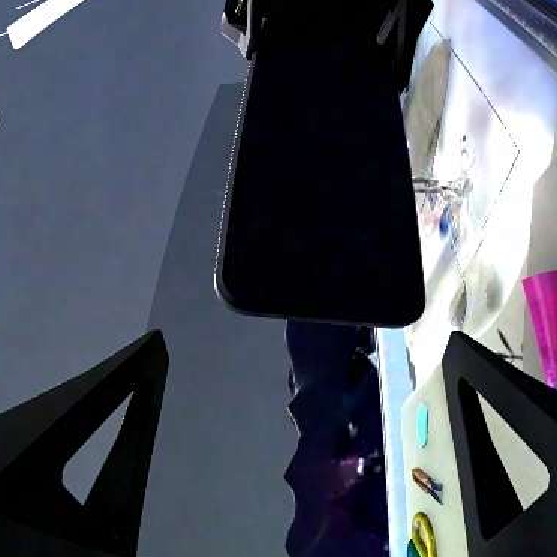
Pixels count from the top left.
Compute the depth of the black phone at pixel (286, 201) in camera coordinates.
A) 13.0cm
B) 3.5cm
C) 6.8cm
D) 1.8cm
A
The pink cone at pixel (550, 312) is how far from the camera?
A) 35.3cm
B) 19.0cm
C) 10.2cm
B
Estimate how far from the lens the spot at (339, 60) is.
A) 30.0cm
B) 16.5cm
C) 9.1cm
B
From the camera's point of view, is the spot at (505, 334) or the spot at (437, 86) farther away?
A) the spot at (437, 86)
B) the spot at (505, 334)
A
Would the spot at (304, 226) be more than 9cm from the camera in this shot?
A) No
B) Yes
B
